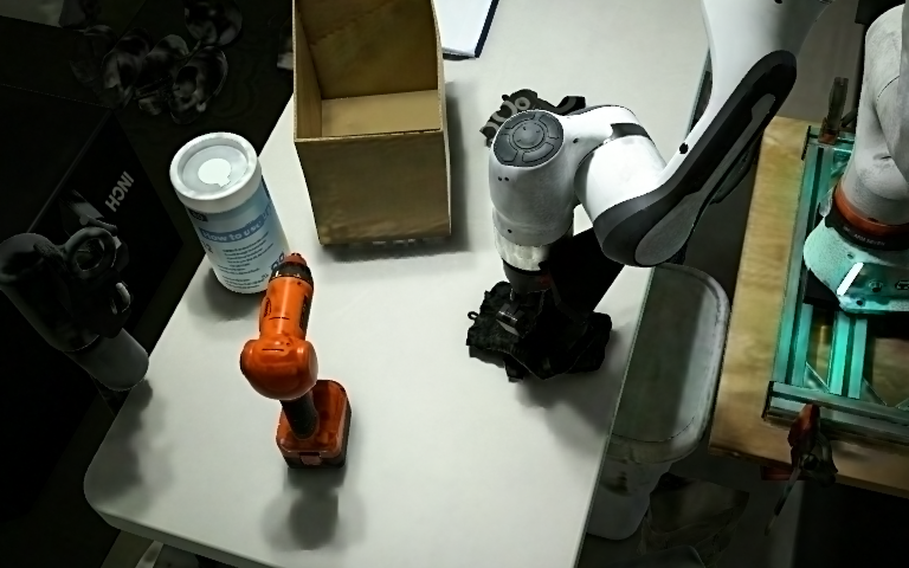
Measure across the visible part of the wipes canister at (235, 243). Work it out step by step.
Physical span ≈ 10.5 cm
Edges: (207, 255), (281, 225)
Span in pixels = sqrt((281 - 207)^2 + (255 - 225)^2) = 80 px
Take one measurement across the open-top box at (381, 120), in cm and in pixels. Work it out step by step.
Physical span ≈ 19.5 cm
Edges: (293, 122), (446, 119)
Span in pixels = sqrt((446 - 293)^2 + (122 - 119)^2) = 153 px
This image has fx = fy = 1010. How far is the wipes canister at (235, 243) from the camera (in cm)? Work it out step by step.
Depth = focal length * physical span / span in pixels = 1010 * 10.5 / 80 = 132.6 cm
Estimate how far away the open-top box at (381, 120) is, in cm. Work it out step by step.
Depth = focal length * physical span / span in pixels = 1010 * 19.5 / 153 = 128.7 cm
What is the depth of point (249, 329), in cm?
135.9
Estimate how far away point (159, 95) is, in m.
2.762
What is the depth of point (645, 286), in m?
1.352
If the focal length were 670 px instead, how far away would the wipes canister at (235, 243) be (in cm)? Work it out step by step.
Depth = focal length * physical span / span in pixels = 670 * 10.5 / 80 = 87.9 cm
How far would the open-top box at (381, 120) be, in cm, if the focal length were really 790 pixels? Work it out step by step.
Depth = focal length * physical span / span in pixels = 790 * 19.5 / 153 = 100.7 cm
